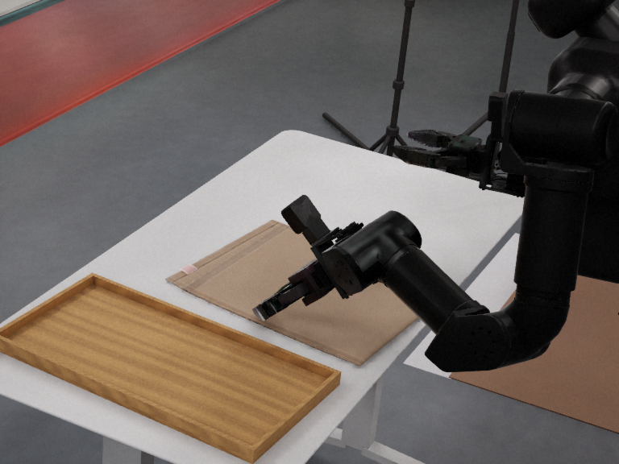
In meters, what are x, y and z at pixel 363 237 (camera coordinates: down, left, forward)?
(0.008, -0.080, 2.016)

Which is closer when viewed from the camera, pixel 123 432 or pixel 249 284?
pixel 123 432

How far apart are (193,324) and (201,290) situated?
12.2 cm

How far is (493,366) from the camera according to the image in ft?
6.06

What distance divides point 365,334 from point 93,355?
462 millimetres

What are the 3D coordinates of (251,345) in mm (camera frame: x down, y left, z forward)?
(187, 96, 2229)

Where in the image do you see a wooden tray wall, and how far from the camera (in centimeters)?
(31, 355), 212.9 centimeters

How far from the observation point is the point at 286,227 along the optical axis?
263.2cm

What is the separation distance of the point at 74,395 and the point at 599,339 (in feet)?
7.13

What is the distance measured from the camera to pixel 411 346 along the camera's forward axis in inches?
149.19

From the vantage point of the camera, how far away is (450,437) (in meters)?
3.42

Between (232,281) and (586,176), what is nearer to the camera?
(586,176)

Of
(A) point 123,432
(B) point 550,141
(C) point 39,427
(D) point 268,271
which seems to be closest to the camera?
(B) point 550,141

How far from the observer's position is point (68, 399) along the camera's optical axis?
206.9 centimetres

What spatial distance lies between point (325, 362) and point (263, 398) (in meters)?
0.16

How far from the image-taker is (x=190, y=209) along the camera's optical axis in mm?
2673

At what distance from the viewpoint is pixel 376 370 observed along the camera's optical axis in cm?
221.9

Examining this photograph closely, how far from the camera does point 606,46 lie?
1931mm
